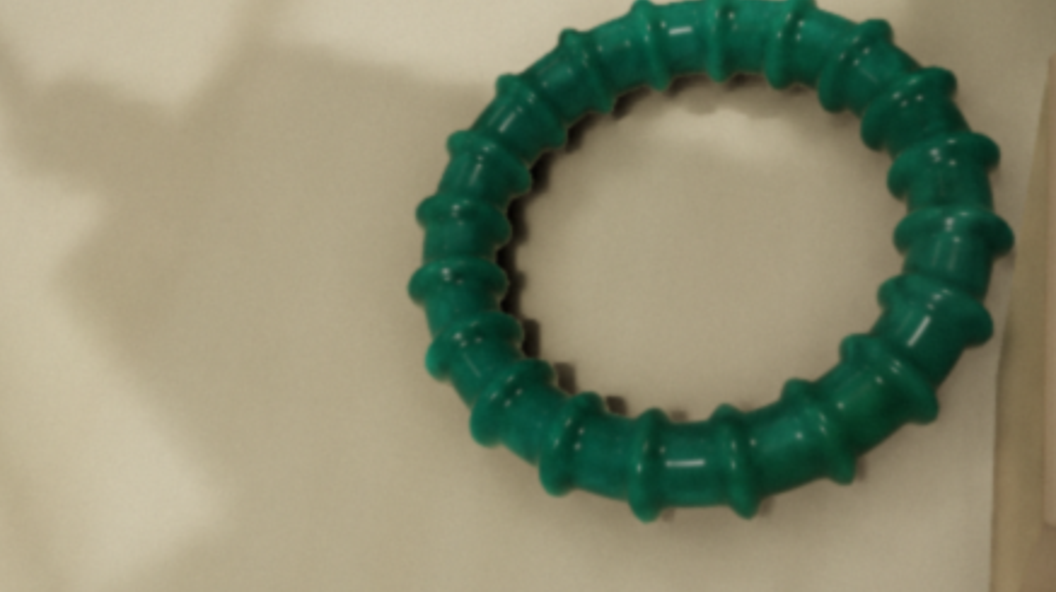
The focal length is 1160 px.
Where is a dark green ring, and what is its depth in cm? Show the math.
Location: (972, 238)
Endpoints: (469, 418), (956, 87)
Span in pixels = sqrt((956 - 469)**2 + (418 - 87)**2) = 589 px
Real span ~ 6.0 cm
Distance from the camera = focal length * real span / span in pixels = 1160 * 6.0 / 589 = 11.8 cm
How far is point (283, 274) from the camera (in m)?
0.15
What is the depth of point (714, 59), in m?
0.13
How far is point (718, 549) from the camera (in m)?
0.12
